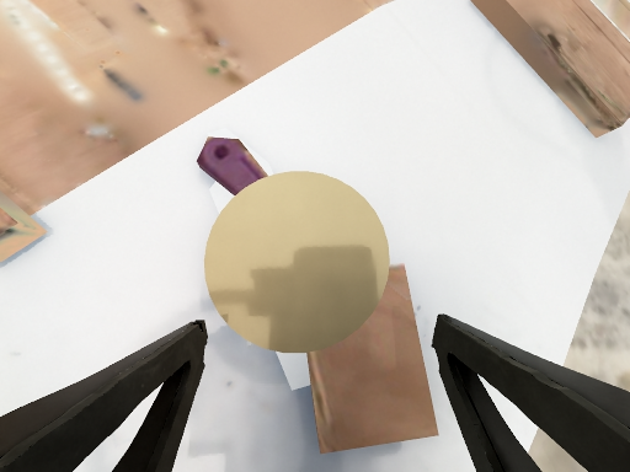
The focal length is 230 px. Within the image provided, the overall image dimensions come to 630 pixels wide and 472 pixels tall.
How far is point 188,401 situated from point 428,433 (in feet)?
0.43

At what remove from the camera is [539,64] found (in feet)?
0.94

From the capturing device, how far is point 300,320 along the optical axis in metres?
0.12

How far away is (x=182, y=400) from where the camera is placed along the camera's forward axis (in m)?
0.08

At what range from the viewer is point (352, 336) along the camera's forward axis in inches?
5.43

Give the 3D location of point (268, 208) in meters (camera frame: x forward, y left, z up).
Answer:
(0.134, 0.026, 0.016)

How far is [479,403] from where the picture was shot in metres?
0.07

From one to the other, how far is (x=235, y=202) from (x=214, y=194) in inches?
1.56

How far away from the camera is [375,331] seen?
14.0cm

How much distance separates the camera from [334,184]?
138mm

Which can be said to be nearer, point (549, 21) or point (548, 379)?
point (548, 379)

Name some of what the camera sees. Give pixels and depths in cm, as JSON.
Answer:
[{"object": "purple tapered bar", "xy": [243, 170], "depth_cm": 16.3}, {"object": "beige disc", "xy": [305, 225], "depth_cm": 13.1}]

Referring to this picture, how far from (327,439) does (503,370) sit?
0.11 meters

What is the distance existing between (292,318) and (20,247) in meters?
0.16

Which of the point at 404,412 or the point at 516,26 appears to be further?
the point at 516,26

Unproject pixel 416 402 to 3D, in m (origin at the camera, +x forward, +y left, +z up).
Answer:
(0.135, -0.059, -0.096)

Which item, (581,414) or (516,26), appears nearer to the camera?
(581,414)

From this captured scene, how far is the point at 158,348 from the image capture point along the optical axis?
0.07 meters
